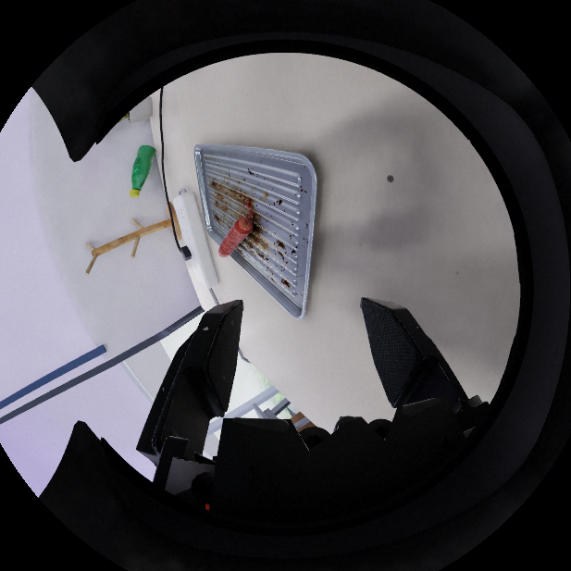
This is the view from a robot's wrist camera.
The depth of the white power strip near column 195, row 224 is 33.2 cm.
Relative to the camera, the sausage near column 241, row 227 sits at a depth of 18.8 cm.
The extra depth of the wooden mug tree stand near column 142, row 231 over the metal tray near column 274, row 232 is 34.0 cm.
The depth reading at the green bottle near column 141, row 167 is 45.3 cm.
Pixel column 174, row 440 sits 3.1 cm from the camera.
